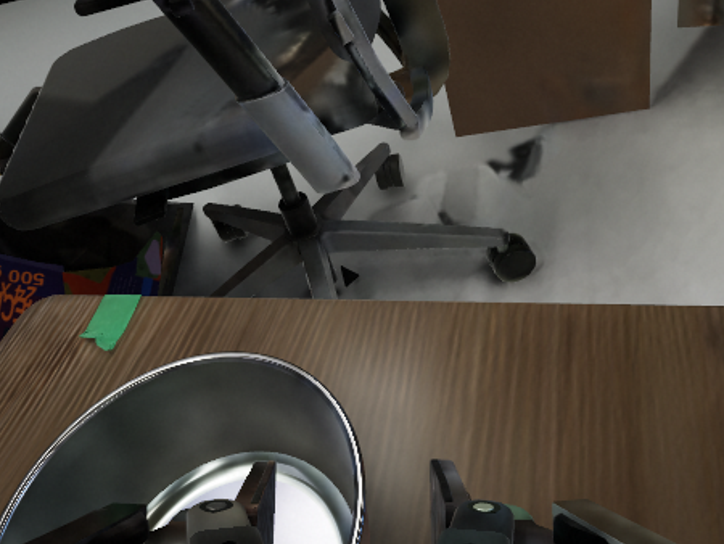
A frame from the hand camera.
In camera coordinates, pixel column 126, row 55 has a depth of 42 in.
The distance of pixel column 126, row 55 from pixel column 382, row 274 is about 24 in.
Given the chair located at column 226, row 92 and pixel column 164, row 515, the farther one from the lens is the chair located at column 226, row 92.
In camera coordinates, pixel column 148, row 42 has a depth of 43 in.
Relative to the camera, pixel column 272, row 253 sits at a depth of 47 in.
